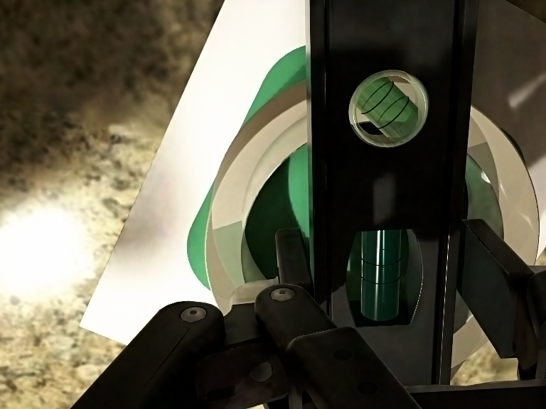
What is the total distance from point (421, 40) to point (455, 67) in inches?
0.46

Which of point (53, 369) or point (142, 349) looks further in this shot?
point (53, 369)

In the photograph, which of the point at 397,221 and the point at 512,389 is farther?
the point at 397,221

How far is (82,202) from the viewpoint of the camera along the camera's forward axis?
0.270 metres

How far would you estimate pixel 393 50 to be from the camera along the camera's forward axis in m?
0.139

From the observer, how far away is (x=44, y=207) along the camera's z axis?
10.66 inches

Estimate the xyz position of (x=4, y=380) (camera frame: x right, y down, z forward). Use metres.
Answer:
(-0.137, 0.090, 0.302)

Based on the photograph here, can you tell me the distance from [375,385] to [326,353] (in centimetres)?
1.1

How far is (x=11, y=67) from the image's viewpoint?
0.817 ft

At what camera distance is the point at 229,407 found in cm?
11.9

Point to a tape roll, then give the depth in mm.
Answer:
(225,241), 172 mm

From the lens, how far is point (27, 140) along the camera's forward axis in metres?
0.260

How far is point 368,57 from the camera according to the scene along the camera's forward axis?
0.139 meters

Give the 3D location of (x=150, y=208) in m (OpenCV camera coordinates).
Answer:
(-0.041, 0.001, 0.199)

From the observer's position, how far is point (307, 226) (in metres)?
0.203

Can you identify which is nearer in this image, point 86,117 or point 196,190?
point 196,190

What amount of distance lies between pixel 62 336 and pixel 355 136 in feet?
0.690

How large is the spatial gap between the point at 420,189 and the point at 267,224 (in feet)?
0.214
